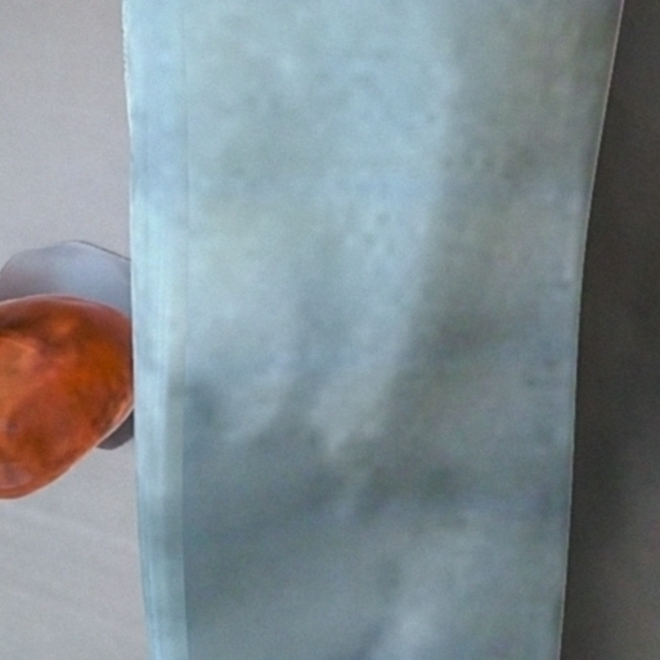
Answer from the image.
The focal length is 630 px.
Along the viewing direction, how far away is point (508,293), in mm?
106 mm
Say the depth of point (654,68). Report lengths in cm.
17.1 cm
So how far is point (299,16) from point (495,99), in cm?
3.2 cm
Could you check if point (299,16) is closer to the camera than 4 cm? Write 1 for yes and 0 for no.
0
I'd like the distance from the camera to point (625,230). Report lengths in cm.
18.3 cm
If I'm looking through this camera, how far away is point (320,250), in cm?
9.6 cm
